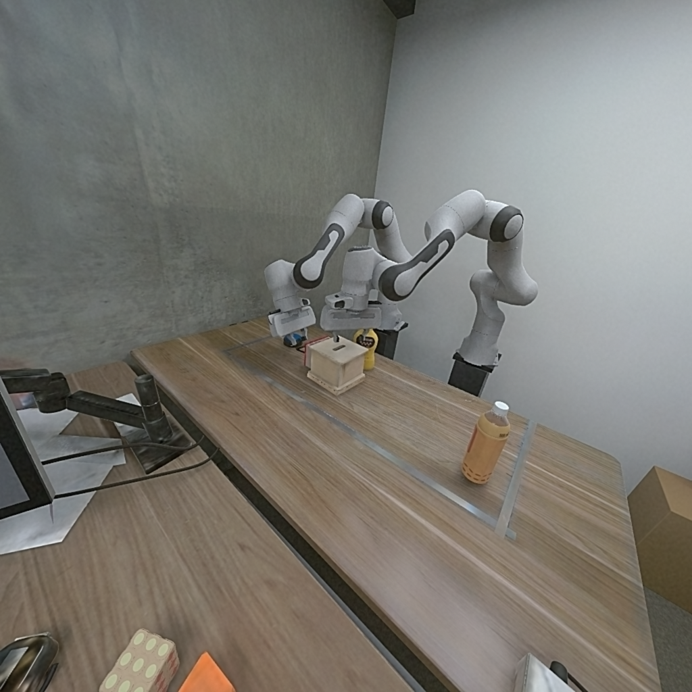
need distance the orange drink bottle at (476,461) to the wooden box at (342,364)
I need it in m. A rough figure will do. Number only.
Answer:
0.4
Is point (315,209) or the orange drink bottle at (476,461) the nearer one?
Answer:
orange drink bottle at (476,461)
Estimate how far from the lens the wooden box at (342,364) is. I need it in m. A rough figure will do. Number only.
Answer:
0.8
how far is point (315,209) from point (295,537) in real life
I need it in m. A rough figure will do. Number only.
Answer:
1.7
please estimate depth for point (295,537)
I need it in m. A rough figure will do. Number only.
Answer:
1.3
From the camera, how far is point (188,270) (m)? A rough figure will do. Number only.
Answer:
1.1
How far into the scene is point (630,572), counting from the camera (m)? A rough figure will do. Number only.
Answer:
0.5
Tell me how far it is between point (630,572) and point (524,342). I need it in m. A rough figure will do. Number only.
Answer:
1.2
